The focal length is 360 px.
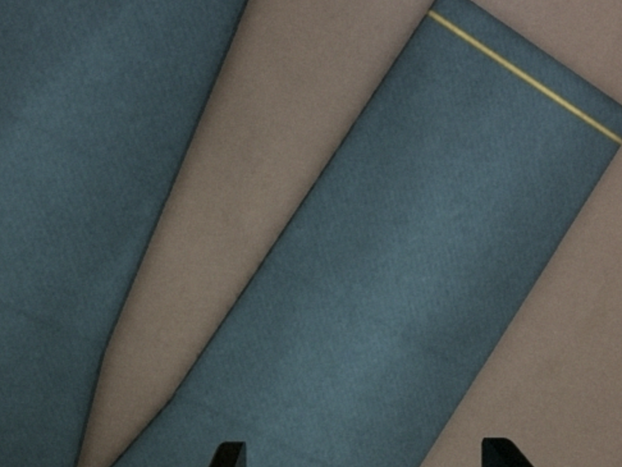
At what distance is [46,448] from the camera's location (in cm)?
19.0

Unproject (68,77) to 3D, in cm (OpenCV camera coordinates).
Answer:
(-10.8, -7.0, 16.3)

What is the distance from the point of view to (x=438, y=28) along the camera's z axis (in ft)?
0.546

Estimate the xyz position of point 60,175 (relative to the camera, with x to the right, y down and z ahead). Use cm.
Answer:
(-11.4, -2.7, 17.0)

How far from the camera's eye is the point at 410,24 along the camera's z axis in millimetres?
170

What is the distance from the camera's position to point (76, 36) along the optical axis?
161mm

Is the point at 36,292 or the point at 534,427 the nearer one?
the point at 36,292

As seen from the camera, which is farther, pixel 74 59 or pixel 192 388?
pixel 192 388

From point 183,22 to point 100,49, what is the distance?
3.9 centimetres

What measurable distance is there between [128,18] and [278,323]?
0.157 m

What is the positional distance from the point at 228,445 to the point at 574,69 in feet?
0.728

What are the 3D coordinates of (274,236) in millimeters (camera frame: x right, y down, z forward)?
(-18, 1, 184)

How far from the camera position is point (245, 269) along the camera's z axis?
0.185 m

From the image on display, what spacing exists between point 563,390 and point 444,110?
6.73 inches

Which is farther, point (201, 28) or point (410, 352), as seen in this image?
point (410, 352)

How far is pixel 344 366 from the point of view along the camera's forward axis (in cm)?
19.0

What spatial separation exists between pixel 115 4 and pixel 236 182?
9.3 cm

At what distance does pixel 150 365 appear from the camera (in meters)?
0.191

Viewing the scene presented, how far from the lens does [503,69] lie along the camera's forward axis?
0.559 ft

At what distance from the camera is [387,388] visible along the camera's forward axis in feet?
0.634

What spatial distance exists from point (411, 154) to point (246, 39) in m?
0.096
